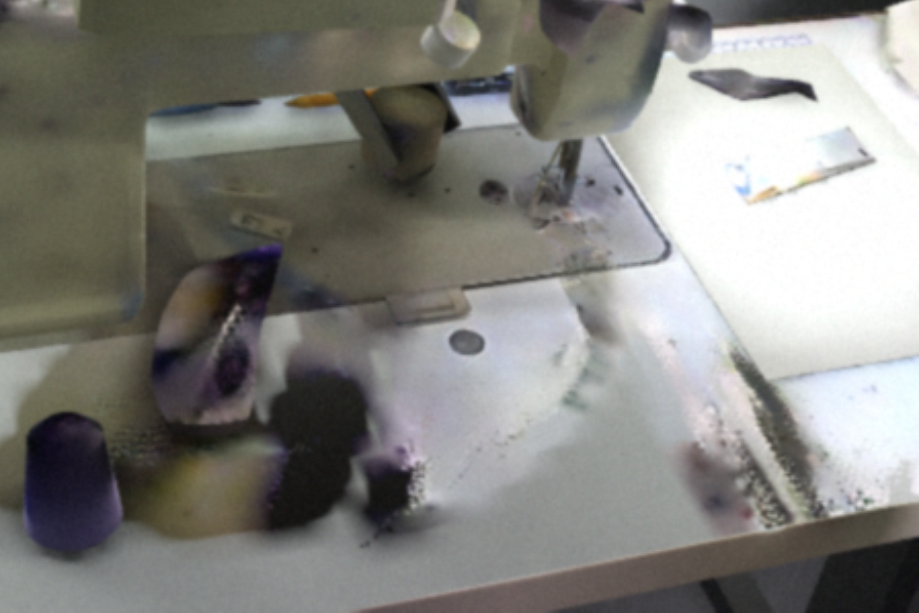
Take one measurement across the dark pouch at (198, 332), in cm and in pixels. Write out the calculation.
Real size: about 6.6 cm
Endpoints: (160, 325), (258, 345)
Size in the image = sqrt((258 - 160)^2 + (345 - 325)^2) = 100 px
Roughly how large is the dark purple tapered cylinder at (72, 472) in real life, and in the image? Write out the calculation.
Real size: about 8.2 cm
Endpoints: (72, 412), (72, 550)
Size in the image = 550 - 412 = 138 px
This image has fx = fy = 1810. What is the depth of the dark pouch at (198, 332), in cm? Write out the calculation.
Distance from the camera = focal length * real size / size in the image = 1810 * 6.6 / 100 = 119.5 cm
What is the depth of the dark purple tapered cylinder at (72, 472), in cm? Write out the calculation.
Distance from the camera = focal length * real size / size in the image = 1810 * 8.2 / 138 = 107.6 cm
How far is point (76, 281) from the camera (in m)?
1.21
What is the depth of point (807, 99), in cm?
154.9
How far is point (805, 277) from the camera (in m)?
1.36
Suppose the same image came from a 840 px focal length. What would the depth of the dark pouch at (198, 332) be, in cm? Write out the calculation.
Distance from the camera = focal length * real size / size in the image = 840 * 6.6 / 100 = 55.4 cm
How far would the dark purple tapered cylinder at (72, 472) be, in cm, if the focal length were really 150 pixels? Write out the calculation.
Distance from the camera = focal length * real size / size in the image = 150 * 8.2 / 138 = 8.9 cm
